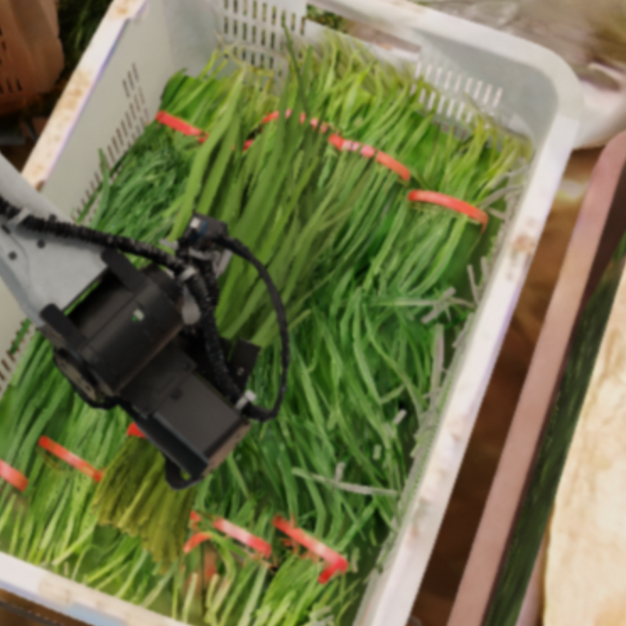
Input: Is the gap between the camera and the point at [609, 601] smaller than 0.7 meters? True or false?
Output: false
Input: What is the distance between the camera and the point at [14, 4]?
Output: roughly 1.38 meters
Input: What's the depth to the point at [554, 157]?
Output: roughly 1.19 meters
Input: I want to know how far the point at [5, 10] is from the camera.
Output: roughly 1.39 meters
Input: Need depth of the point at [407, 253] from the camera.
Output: roughly 1.25 meters
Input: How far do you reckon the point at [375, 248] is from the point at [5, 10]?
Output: roughly 0.51 meters
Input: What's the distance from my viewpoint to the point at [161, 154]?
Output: roughly 1.32 meters
